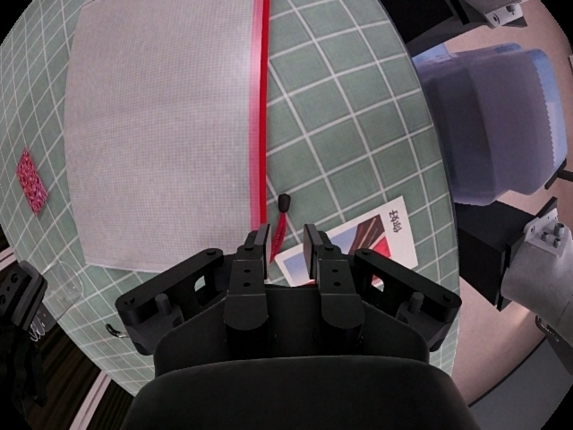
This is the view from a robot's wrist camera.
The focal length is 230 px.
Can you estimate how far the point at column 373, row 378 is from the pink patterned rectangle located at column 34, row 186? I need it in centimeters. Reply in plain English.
The 3D distance between the pink patterned rectangle located at column 34, row 186 and the point at column 373, row 378 comes to 39.8 cm.
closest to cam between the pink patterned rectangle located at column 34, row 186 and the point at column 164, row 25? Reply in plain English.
Looking at the pink patterned rectangle located at column 34, row 186 and the point at column 164, row 25, what sits nearer the lens is the point at column 164, row 25.
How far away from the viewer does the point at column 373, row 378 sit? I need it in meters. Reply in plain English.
From the viewpoint of this photo, the point at column 373, row 378 is 0.021 m away.
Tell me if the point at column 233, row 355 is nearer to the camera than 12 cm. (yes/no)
Yes.
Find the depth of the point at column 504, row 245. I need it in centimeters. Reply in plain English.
The camera is separated from the point at column 504, row 245 by 26.5 cm.
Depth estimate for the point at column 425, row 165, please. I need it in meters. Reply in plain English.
The point at column 425, row 165 appears at a camera distance of 0.205 m.
